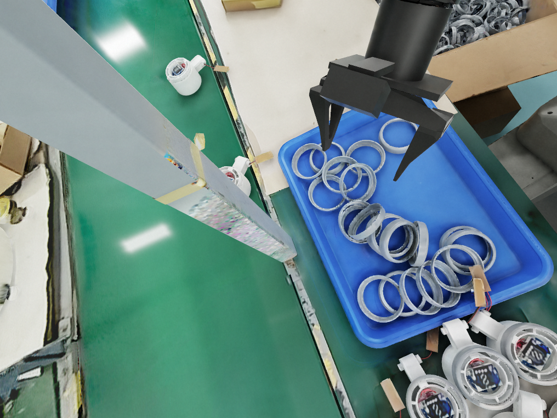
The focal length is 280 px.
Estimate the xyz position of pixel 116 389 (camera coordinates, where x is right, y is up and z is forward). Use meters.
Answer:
(-0.259, -0.288, 0.456)

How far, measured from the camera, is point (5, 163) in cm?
59.7

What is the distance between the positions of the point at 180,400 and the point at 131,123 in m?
0.456

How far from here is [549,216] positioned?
27.73 inches

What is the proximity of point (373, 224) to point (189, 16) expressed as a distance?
665mm

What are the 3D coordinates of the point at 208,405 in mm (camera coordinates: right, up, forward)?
(-102, -285, 414)

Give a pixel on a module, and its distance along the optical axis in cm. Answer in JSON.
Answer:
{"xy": [394, 396], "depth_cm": 33.5}

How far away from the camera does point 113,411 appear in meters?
0.446

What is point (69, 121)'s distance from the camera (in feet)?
0.333

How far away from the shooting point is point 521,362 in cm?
30.6

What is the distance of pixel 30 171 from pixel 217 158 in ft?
1.484

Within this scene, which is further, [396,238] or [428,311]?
[396,238]

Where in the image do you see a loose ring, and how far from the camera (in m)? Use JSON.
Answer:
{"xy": [437, 309], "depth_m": 0.358}

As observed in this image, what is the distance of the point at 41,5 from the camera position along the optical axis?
9.0 cm

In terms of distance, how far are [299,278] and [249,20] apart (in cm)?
55.8

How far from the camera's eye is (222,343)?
1.427 feet

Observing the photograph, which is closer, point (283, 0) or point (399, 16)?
point (399, 16)

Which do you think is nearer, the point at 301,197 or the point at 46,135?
the point at 46,135

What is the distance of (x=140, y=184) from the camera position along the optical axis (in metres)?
0.148

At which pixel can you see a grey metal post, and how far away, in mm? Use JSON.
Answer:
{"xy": [154, 158], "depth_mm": 134}
